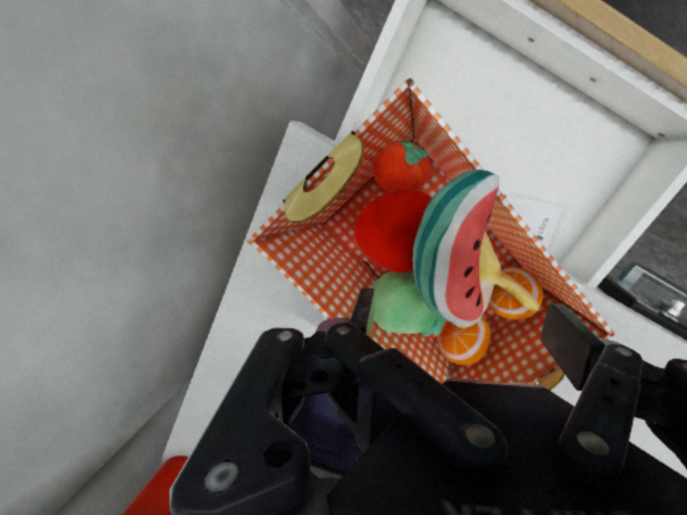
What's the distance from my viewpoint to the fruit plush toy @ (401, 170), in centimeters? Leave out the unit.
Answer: 26.4
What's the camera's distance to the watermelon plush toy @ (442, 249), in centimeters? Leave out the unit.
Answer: 20.4
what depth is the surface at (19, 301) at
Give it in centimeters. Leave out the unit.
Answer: 28.7
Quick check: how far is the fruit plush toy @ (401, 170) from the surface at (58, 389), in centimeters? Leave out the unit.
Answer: 40.5
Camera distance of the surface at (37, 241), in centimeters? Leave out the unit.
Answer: 27.3
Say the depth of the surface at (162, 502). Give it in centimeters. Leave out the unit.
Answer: 49.5
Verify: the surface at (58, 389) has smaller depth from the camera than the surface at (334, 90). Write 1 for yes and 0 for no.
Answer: 1
